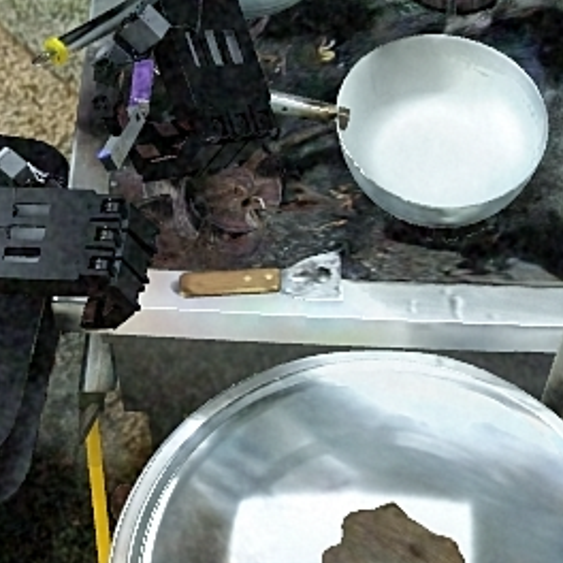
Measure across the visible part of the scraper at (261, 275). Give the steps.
Actual span ≈ 18.4 cm
Opposite edges: (179, 275), (340, 275)
Apparent span = 340 - 179 = 161 px
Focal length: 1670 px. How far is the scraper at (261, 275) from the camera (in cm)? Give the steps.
Depth = focal length · actual span / apparent span = 1670 · 18.4 / 161 = 190.9 cm
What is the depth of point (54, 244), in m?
1.697
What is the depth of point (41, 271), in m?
1.687
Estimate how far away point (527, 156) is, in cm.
195.4
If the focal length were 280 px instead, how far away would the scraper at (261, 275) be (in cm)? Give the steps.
Depth = focal length · actual span / apparent span = 280 · 18.4 / 161 = 32.0 cm
